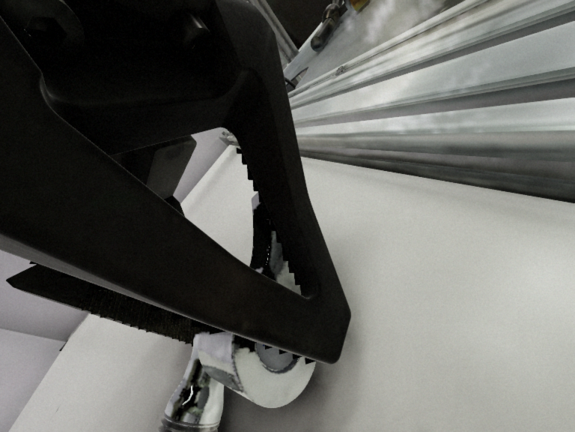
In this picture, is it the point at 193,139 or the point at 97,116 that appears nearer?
the point at 97,116

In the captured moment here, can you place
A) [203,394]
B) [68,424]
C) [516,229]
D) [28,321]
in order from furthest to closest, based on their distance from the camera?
[28,321], [68,424], [203,394], [516,229]

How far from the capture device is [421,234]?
2.49 inches

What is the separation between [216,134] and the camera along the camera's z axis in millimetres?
569

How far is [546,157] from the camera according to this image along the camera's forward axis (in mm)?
49

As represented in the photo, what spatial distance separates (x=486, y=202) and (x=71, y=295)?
5.71 inches

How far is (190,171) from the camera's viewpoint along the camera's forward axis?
0.572 m

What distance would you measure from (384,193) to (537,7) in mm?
75

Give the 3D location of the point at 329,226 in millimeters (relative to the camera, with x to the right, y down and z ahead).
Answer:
(20, 5, 94)

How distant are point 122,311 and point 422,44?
0.631 ft

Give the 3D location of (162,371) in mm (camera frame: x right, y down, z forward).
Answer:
(-77, 96, 123)

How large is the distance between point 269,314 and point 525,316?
2.03 inches

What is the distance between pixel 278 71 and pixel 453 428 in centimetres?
8.4

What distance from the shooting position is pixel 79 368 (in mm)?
274

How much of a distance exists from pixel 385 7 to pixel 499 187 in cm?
24.7

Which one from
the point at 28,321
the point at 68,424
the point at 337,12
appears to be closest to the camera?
the point at 68,424

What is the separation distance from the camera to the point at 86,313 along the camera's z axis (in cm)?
58.3

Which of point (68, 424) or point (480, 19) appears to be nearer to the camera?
point (480, 19)

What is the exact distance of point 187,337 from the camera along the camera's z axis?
0.094m

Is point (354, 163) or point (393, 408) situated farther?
point (354, 163)

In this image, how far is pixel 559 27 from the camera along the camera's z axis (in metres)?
0.057

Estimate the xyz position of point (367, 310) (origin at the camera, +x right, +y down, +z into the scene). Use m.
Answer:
(0.025, 0.029, 0.061)

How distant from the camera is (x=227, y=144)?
0.588 metres
